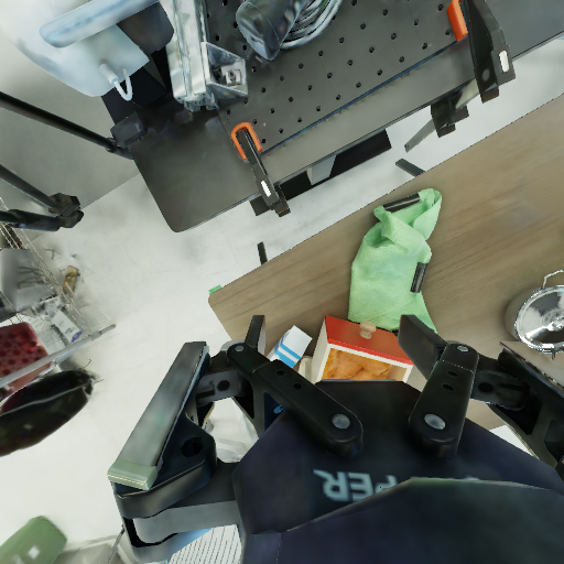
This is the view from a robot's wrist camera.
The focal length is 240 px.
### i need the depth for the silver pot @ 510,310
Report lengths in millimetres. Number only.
365

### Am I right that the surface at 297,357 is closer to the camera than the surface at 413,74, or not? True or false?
False

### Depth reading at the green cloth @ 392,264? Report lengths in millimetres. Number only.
346

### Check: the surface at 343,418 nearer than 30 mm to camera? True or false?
False

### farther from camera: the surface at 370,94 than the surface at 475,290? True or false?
False

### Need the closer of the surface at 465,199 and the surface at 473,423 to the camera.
surface at 473,423

